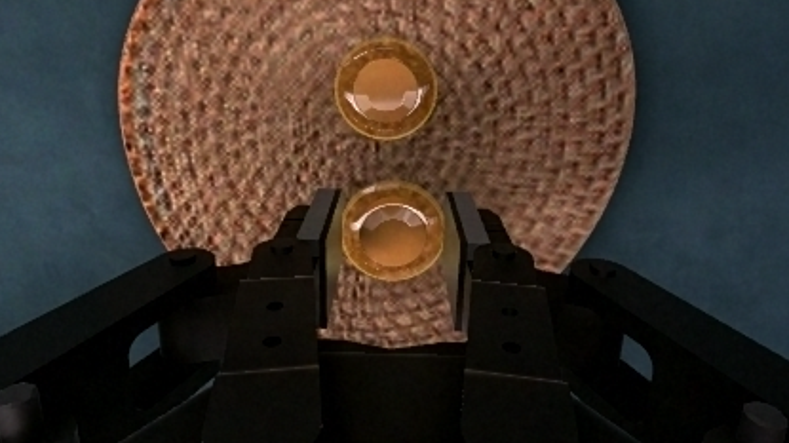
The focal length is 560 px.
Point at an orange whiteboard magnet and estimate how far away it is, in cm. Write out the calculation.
Position in the image: (373, 221)
Edge pixels: (393, 180), (393, 281)
Size in the image = 281 − 180 = 101 px
Real size ≈ 3.0 cm
Distance = focal length × real size / size in the image = 560 × 3.0 / 101 = 16.6 cm
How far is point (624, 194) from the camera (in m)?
0.184
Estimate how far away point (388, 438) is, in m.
0.067
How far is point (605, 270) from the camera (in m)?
0.105
